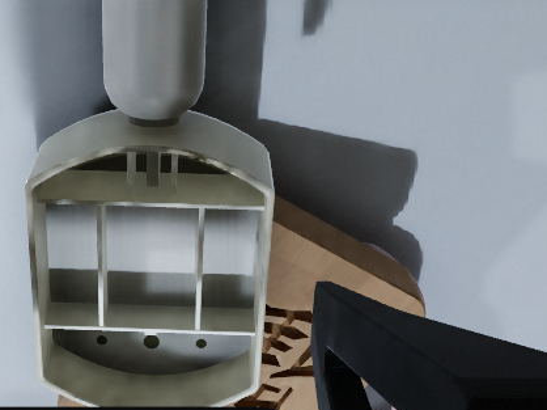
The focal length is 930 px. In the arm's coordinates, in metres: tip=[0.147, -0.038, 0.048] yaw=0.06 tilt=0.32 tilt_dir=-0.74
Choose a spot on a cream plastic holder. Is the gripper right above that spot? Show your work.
Cream plastic holder: at (156, 193)
Where the gripper would land: (130, 244)
Gap right in the picture ~ 0.005 m
Gap up in the picture ~ 0.015 m
Picture right, in the arm's axes = (cos(yaw), sin(yaw)) = (cos(0.06), sin(0.06)) = (0.998, 0.060)
Picture up, in the arm's axes = (-sin(yaw), cos(yaw)) = (-0.060, 0.998)
Move = gap right * picture right + gap up * picture up = 0.005 * (0.998, 0.060) + 0.015 * (-0.060, 0.998) = (0.004, 0.015) m
Target = tip + move = (0.147, -0.038) + (0.004, 0.015) = (0.151, -0.023) m
Distance to move = sqrt(0.004**2 + 0.015**2) = 0.016 m
Lined up (within 0.02 m)? 0.016 < 0.02, so yes
